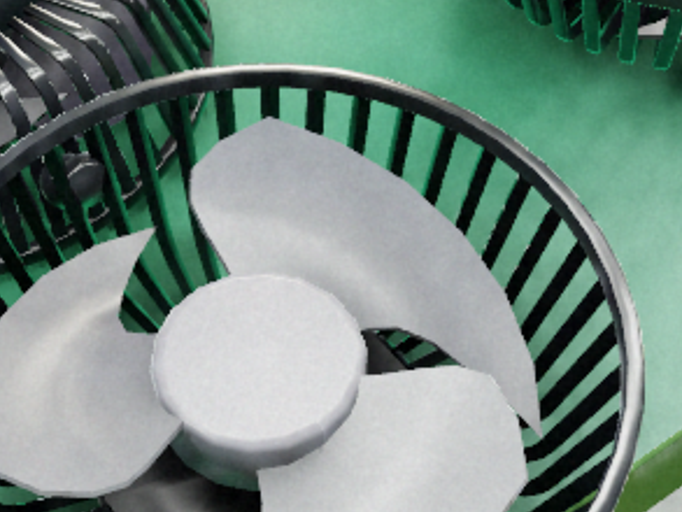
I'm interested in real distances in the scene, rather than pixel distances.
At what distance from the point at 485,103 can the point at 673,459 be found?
10.5 centimetres

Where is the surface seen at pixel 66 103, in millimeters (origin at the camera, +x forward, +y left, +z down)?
(398, 70, -39)

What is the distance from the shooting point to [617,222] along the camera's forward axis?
384 millimetres

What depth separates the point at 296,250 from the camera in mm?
329

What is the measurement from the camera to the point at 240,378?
0.992 ft

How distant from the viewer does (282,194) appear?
0.334 meters

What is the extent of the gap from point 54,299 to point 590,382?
4.76 inches

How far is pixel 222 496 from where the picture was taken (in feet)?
1.063

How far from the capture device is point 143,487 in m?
0.325

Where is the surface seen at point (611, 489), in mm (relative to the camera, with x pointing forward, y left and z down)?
(283, -48, 42)

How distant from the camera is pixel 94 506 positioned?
33.6cm

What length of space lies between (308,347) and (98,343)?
48 millimetres

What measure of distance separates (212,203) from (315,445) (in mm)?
59

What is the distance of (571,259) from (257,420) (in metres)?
0.075

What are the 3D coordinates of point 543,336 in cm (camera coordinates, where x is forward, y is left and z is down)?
(36.4, -4.6, 1.8)

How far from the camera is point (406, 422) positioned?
30.0 cm

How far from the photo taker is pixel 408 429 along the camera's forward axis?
299mm
